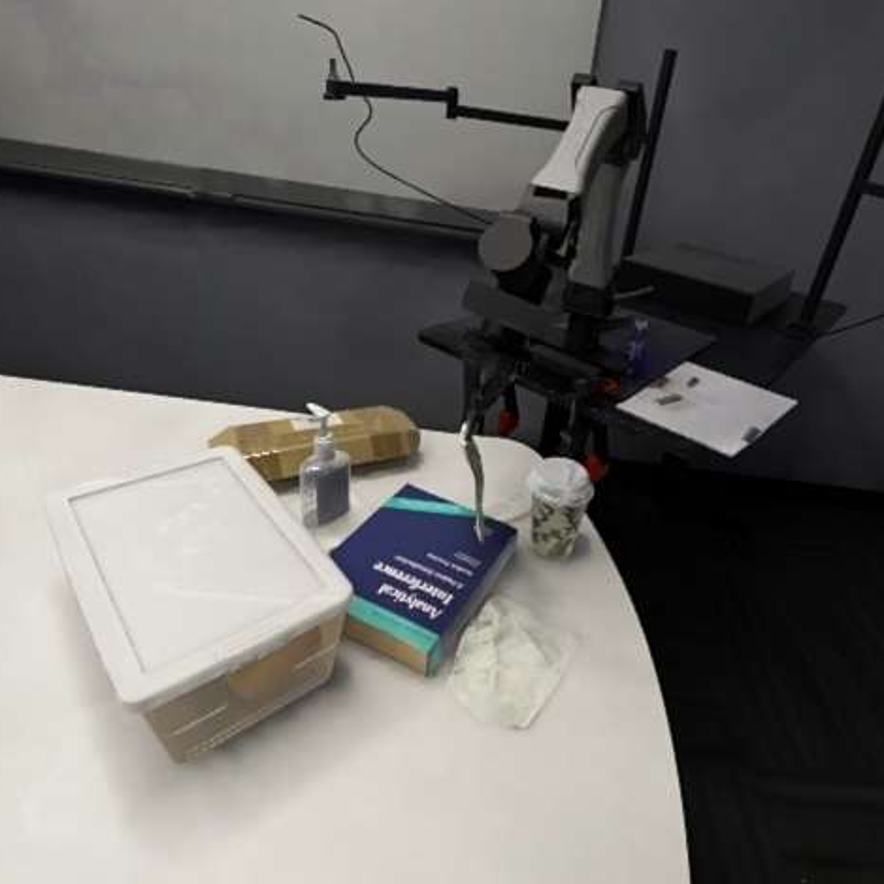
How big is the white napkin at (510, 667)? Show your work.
Physical span ≈ 11.8 cm
Edge pixels: (460, 640), (552, 689)
Span in the image = √((552 - 460)² + (689 - 640)²) = 104 px
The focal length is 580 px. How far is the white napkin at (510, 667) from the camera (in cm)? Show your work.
Distance from the camera = focal length · physical span / span in the image = 580 · 11.8 / 104 = 65.8 cm
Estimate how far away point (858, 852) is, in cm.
123.7
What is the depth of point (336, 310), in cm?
200.5
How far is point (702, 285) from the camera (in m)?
1.45
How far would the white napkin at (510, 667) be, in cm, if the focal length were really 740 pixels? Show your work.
Distance from the camera = focal length · physical span / span in the image = 740 · 11.8 / 104 = 84.0 cm
